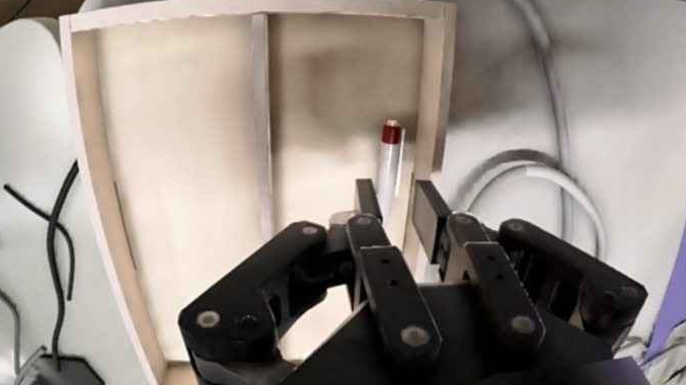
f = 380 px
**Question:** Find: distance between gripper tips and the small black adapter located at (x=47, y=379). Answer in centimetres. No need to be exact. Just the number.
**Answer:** 38

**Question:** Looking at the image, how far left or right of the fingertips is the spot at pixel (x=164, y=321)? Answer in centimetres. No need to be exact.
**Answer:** 14 left

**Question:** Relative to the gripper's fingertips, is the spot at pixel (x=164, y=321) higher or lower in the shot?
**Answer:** Lower

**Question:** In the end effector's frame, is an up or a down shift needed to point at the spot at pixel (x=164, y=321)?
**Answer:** down

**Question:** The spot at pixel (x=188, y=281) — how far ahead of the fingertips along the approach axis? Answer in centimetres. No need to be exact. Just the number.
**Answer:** 3

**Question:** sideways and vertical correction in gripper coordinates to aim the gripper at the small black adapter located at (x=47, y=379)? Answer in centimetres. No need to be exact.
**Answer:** 31 left, then 22 down

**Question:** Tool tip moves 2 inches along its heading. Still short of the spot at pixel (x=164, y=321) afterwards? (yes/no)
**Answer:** No

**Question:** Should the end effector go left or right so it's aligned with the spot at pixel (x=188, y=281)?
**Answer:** left

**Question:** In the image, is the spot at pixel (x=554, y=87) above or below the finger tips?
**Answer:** Above

